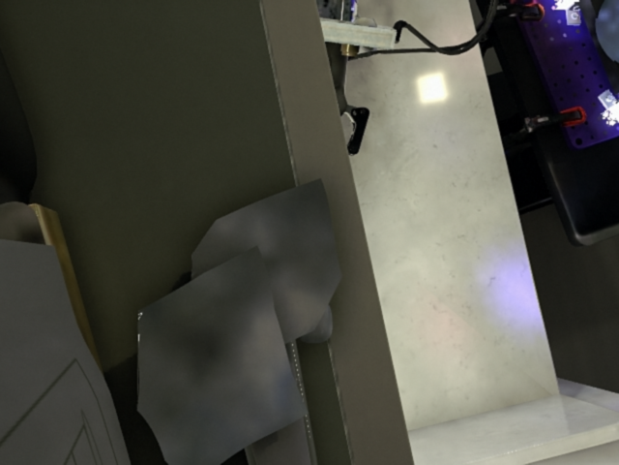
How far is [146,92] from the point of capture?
16.9cm

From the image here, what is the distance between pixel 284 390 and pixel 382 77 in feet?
2.209

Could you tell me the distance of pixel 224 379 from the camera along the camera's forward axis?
0.444ft

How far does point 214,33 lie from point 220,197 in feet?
0.177

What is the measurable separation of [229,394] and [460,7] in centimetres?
77.7

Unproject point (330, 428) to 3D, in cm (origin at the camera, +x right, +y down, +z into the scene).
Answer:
(0.6, 5.9, 16.1)

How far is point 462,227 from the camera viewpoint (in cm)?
73.1

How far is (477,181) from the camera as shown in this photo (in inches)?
29.19

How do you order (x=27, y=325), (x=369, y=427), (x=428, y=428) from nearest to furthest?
1. (x=27, y=325)
2. (x=369, y=427)
3. (x=428, y=428)

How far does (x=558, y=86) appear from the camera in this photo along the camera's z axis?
2.837ft

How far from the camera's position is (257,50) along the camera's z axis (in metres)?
0.174

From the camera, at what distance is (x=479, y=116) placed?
2.474ft

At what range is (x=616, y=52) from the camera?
0.819m

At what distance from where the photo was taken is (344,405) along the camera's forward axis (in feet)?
0.530

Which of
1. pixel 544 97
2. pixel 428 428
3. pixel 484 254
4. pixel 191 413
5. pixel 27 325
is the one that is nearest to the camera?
pixel 27 325

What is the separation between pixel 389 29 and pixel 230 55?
17.03 inches

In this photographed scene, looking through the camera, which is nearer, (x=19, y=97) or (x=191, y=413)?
(x=191, y=413)

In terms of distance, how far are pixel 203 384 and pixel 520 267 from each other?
2.225 ft

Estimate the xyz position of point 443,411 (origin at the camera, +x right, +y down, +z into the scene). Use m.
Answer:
(0.177, 0.236, 0.697)

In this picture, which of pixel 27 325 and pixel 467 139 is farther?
pixel 467 139

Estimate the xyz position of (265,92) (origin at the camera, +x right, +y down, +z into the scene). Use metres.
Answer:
(-0.014, -0.045, 0.172)

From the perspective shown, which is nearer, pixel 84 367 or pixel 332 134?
pixel 84 367

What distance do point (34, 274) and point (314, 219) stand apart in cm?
6.9
